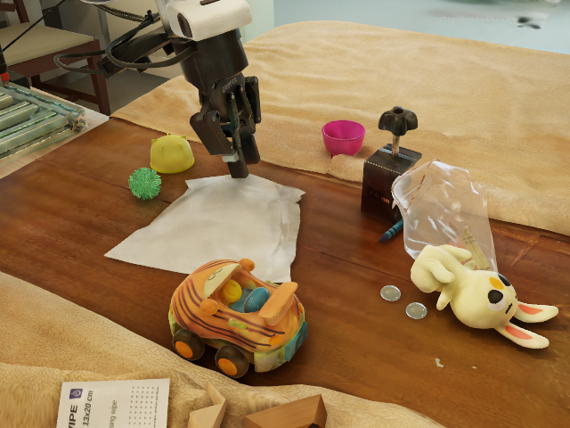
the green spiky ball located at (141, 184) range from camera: 71.2cm
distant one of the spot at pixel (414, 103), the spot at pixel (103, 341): the spot at pixel (414, 103)
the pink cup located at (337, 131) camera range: 82.2cm
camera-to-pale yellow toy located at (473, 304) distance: 52.2cm
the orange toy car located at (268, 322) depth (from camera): 47.7cm
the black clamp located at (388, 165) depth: 64.8cm
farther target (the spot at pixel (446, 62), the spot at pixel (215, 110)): the spot at pixel (446, 62)
